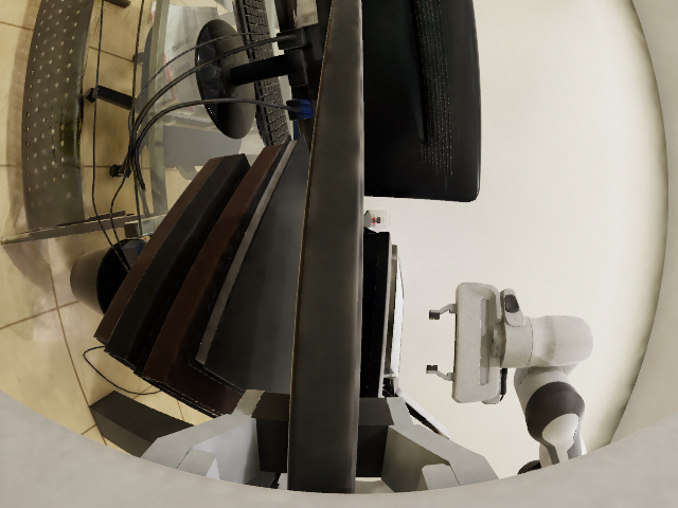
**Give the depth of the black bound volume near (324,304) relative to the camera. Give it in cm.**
6.7 cm

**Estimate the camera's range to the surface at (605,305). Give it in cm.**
130.5 cm

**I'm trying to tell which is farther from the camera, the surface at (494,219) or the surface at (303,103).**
The surface at (494,219)

